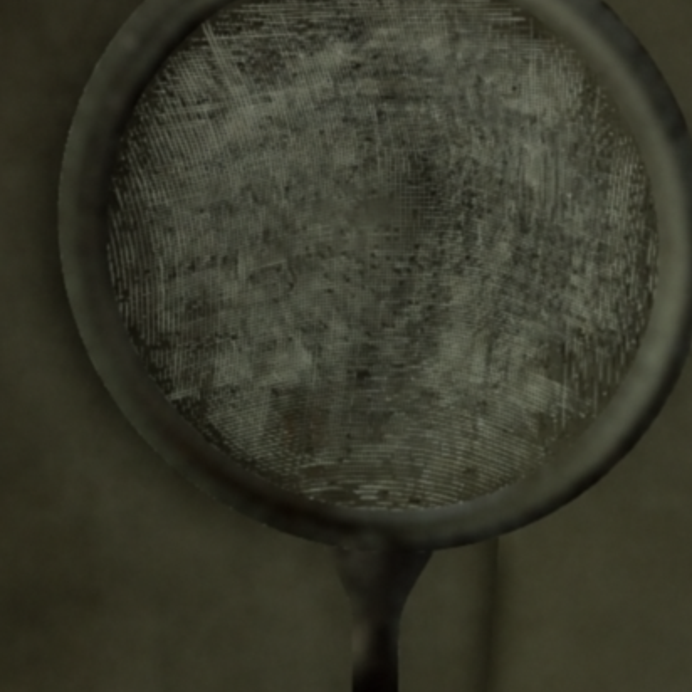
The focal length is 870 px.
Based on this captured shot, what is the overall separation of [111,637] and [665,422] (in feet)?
0.390

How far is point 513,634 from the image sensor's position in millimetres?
215

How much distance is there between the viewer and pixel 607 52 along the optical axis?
0.378ft

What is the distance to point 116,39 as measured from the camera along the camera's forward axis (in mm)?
126

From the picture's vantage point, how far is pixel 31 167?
15.1 cm

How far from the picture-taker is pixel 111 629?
0.167 metres

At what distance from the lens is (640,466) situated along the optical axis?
0.181m

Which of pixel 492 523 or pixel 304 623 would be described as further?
pixel 304 623

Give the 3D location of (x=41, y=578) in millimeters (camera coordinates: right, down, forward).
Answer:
(-55, 42, 159)

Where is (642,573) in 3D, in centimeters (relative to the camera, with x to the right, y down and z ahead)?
(6.4, 4.9, 18.1)

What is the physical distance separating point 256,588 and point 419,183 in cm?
9.3

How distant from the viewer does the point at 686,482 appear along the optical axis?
0.172m

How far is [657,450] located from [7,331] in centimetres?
12.8

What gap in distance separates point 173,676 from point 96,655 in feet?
0.057

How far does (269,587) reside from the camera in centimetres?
18.5

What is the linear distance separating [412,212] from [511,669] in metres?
0.118

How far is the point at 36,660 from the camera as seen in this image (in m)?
0.160

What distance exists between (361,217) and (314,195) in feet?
0.040

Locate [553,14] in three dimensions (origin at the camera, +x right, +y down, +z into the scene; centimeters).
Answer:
(2.8, -4.4, 11.6)
